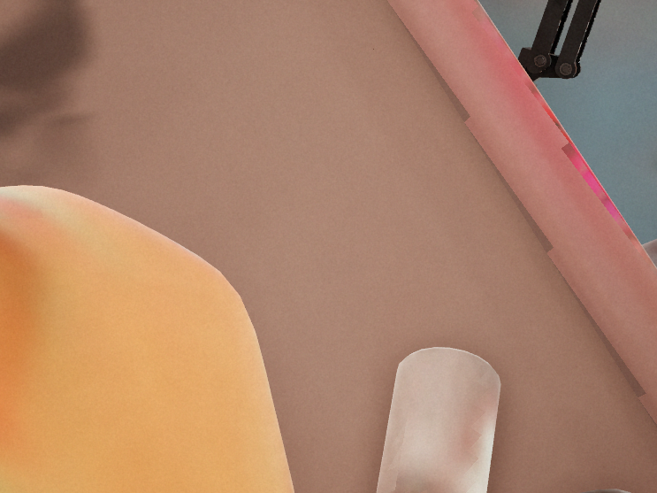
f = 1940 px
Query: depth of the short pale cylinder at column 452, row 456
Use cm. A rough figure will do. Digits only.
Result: 42
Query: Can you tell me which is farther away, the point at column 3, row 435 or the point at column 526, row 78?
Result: point at column 526, row 78
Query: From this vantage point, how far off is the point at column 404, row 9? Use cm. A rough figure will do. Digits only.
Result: 52
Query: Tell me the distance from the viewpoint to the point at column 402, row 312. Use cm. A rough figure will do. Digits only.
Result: 47
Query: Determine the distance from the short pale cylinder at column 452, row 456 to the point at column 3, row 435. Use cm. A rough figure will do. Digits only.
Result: 15
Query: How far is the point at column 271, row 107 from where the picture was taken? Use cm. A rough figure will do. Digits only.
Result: 51
